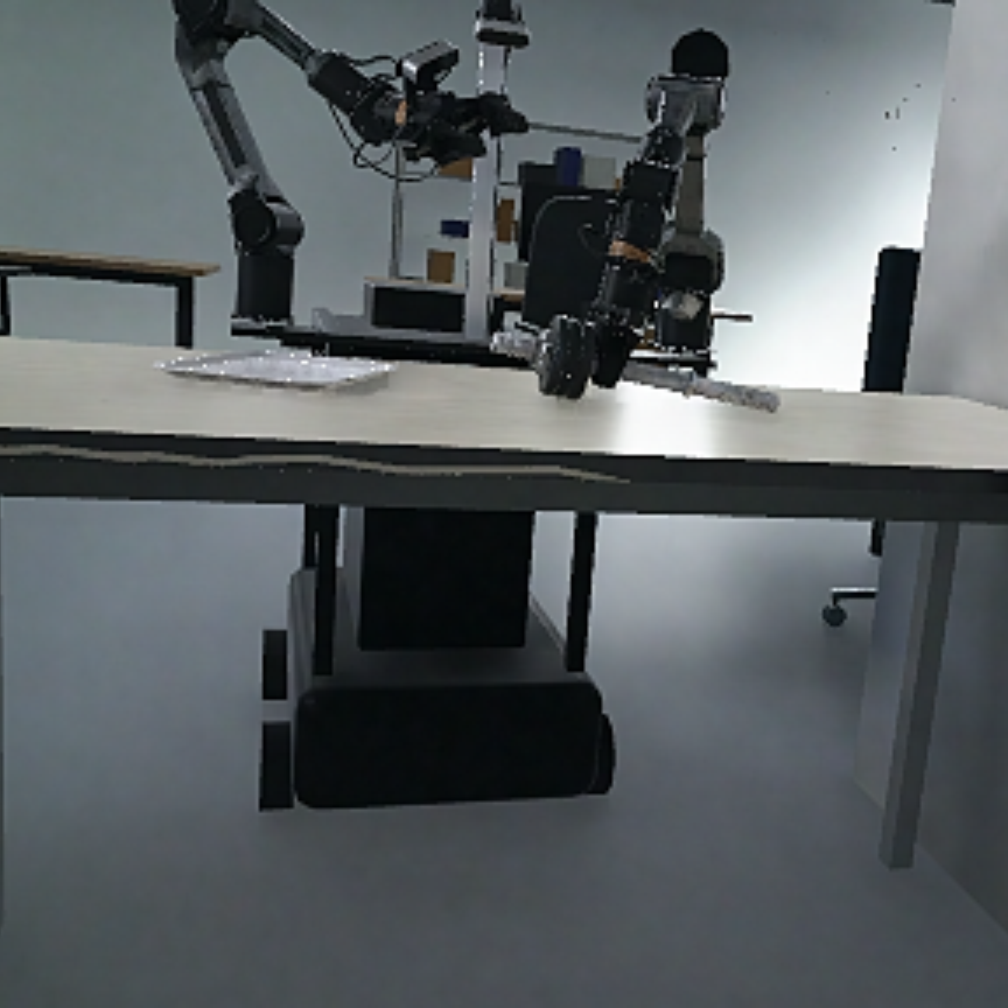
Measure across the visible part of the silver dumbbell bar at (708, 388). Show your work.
Actual span ~ 19.7 cm
Edge pixels: (623, 373), (780, 401)
Span in the image = sqrt((780 - 623)**2 + (401 - 373)**2) = 159 px
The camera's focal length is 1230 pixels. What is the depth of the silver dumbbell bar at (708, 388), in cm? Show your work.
Depth = focal length * actual span / span in the image = 1230 * 19.7 / 159 = 152.4 cm
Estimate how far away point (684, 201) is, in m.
1.738
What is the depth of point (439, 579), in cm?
202.5
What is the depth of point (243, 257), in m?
1.619
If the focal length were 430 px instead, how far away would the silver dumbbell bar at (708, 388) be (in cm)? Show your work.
Depth = focal length * actual span / span in the image = 430 * 19.7 / 159 = 53.3 cm
